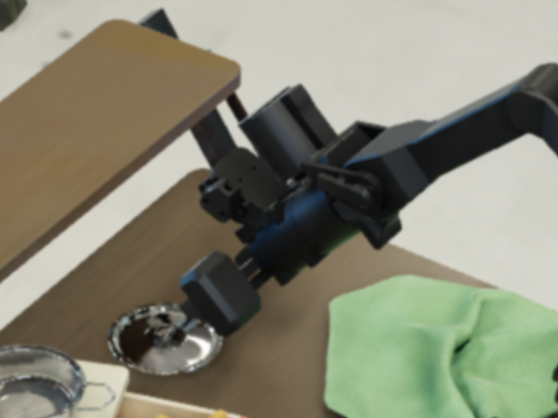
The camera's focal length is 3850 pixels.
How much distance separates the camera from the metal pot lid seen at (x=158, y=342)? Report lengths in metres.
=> 3.29
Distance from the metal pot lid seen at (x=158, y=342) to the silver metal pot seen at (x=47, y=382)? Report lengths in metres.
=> 0.24
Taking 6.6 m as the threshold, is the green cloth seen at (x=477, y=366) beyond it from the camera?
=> nope
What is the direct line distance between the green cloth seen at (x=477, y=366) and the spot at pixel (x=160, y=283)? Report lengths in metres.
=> 0.30
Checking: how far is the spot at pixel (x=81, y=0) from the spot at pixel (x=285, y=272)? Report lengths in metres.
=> 1.87
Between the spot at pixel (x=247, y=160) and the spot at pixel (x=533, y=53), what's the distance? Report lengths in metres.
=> 1.78
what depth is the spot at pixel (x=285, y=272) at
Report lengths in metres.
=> 3.18
